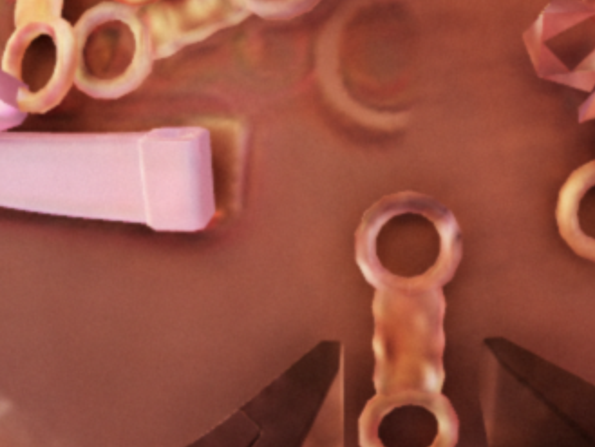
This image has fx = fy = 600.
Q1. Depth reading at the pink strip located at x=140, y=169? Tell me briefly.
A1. 106 mm.

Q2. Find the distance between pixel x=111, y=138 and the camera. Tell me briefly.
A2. It's 106 mm away.

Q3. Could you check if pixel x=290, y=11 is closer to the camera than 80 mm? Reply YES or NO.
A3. NO.

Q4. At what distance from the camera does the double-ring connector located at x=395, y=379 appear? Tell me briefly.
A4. I'd say 114 mm.

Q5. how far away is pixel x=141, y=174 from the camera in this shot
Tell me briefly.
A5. 106 mm, roughly.

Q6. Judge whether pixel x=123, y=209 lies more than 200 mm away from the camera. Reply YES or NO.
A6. NO.

